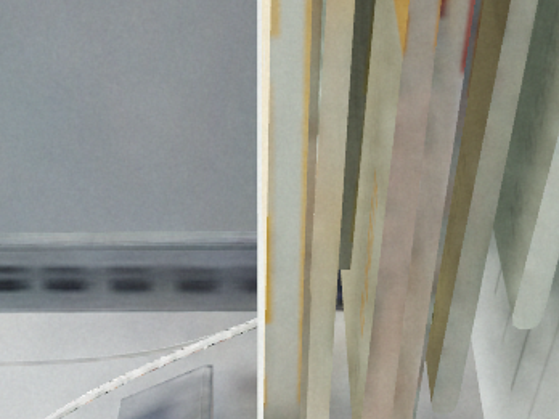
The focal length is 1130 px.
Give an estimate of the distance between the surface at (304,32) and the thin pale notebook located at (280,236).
approximately 19 millimeters
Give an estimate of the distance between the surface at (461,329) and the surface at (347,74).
approximately 59 millimeters
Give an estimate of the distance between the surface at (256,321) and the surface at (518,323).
approximately 241 millimeters
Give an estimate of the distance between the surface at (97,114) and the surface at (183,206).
approximately 46 millimeters
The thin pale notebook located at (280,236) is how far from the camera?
approximately 90 millimeters
